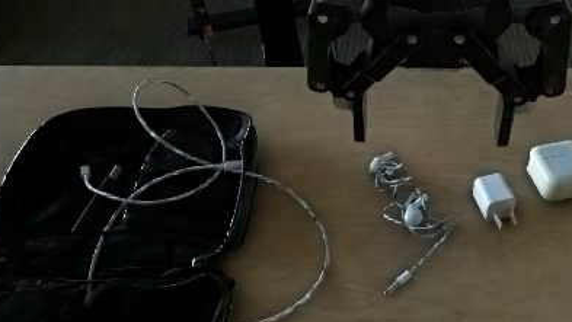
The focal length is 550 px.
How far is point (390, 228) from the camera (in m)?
0.460
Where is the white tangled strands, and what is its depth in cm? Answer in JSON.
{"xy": [412, 213], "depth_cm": 43.9}
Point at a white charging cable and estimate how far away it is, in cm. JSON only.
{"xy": [86, 172], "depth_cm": 50.5}
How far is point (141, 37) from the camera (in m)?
2.014
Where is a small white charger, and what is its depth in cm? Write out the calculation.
Location: (492, 188)
Edges: (483, 176), (504, 217)
Size in pixels = sqrt((504 - 483)^2 + (217 - 176)^2) = 46 px
Actual size ≈ 3.7 cm
Depth = focal length * actual size / size in pixels = 550 * 3.7 / 46 = 44.2 cm
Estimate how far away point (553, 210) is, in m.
0.463
